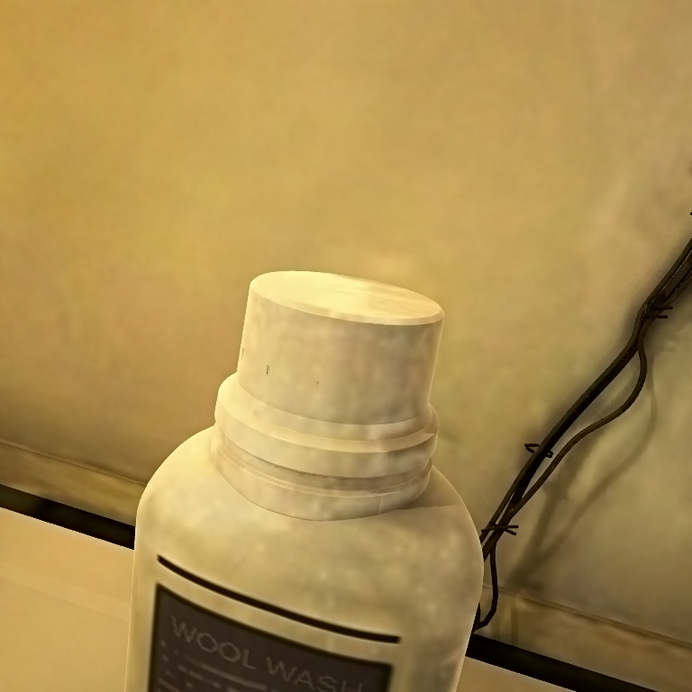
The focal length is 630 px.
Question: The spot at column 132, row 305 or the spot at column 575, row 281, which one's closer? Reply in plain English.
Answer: Depth-wise, of the spot at column 575, row 281 and the spot at column 132, row 305, the nearer is the spot at column 575, row 281.

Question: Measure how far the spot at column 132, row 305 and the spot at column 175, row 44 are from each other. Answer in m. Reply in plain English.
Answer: distance from the spot at column 132, row 305 to the spot at column 175, row 44 is roughly 0.191m

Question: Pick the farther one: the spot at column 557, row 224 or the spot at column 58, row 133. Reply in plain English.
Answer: When the spot at column 557, row 224 and the spot at column 58, row 133 are compared by camera distance, the farther is the spot at column 58, row 133.

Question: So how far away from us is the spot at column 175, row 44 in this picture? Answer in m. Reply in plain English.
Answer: As far as I can tell, the spot at column 175, row 44 is 0.430m from the camera.

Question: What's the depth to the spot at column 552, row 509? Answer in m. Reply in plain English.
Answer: The camera is separated from the spot at column 552, row 509 by 0.444m.

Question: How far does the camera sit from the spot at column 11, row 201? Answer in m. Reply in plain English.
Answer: Relative to the camera, the spot at column 11, row 201 sits at a depth of 0.492m.

